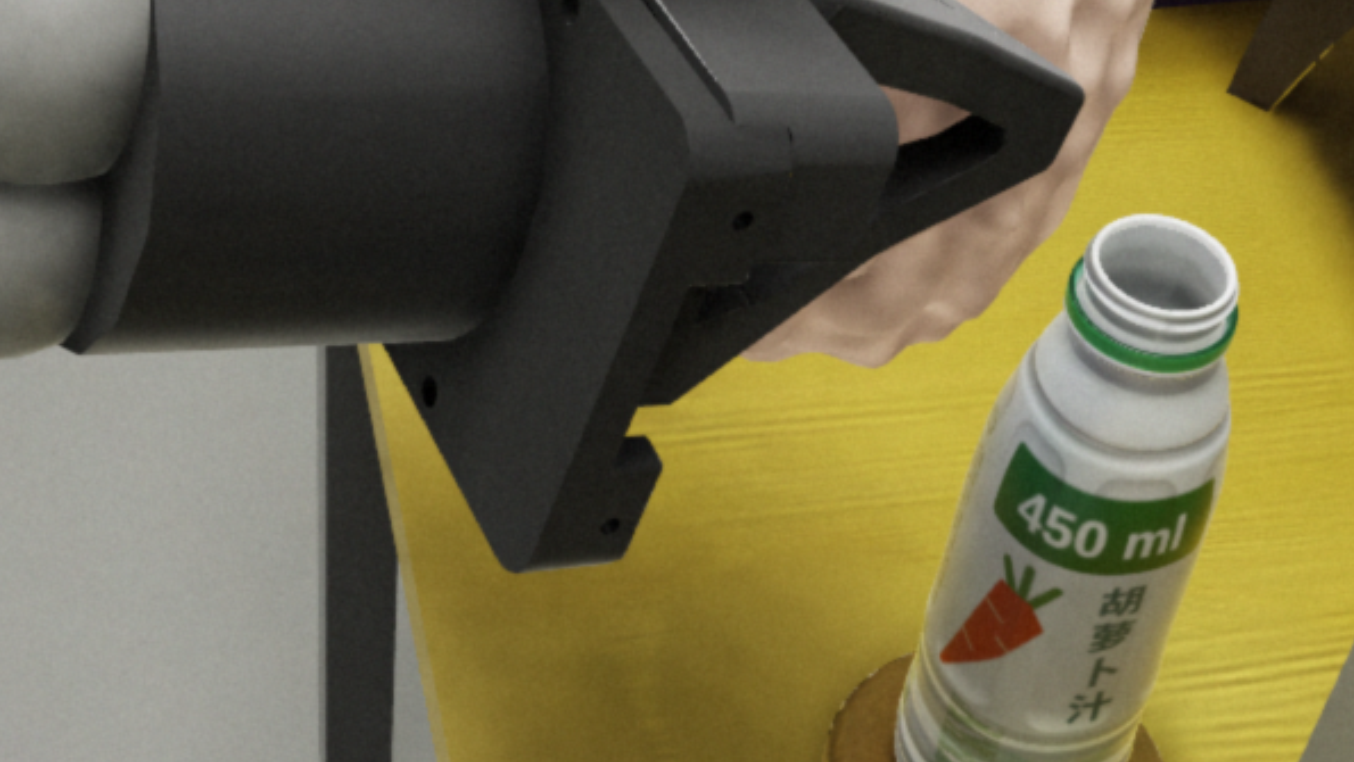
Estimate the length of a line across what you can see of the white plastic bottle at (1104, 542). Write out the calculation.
Real size: about 6.0 cm
Edges: (960, 493), (1191, 573)
Size in pixels = sqrt((1191 - 960)^2 + (573 - 493)^2) = 244 px
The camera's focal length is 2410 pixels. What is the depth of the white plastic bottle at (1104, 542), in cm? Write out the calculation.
Depth = focal length * real size / size in pixels = 2410 * 6.0 / 244 = 59.3 cm
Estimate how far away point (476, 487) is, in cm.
28.7
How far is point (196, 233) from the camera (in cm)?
25.2
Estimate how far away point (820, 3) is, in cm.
28.3
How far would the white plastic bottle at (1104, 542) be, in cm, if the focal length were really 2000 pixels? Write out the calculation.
Depth = focal length * real size / size in pixels = 2000 * 6.0 / 244 = 49.2 cm
